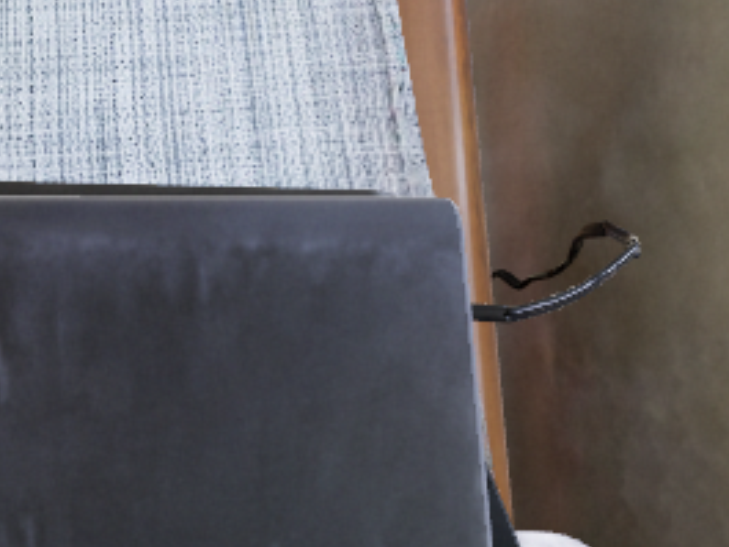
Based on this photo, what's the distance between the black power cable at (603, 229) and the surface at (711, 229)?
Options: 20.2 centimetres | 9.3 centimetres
9.3 centimetres
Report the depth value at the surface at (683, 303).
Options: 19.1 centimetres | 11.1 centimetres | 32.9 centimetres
32.9 centimetres
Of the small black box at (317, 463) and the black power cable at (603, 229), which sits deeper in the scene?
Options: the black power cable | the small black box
the black power cable
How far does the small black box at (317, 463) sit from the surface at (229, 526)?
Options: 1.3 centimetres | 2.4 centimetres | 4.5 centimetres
1.3 centimetres
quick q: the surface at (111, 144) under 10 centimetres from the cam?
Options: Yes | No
No
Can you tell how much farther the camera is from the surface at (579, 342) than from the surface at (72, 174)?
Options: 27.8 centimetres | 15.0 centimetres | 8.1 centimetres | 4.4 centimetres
15.0 centimetres
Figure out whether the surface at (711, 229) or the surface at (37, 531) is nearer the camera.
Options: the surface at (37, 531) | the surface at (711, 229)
the surface at (37, 531)
